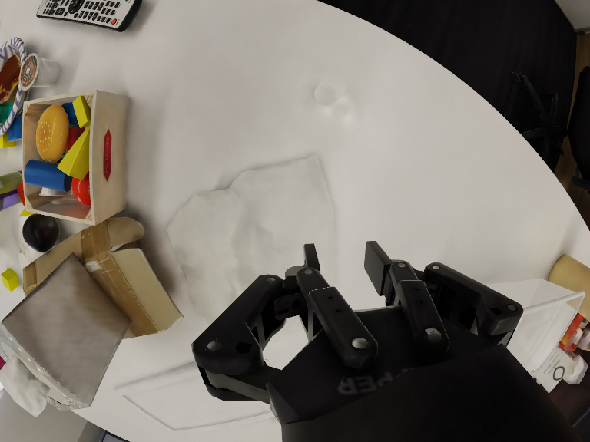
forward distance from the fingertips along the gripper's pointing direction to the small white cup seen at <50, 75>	77 millimetres
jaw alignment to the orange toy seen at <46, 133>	left 295 millimetres and up 112 millimetres
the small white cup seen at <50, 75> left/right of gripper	left
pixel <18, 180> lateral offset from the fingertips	left 429 millimetres
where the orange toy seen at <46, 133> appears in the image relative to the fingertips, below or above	above
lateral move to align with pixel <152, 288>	left 182 millimetres
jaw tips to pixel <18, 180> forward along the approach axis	74 millimetres
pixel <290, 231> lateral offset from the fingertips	left 32 millimetres
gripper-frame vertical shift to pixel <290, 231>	down 21 millimetres
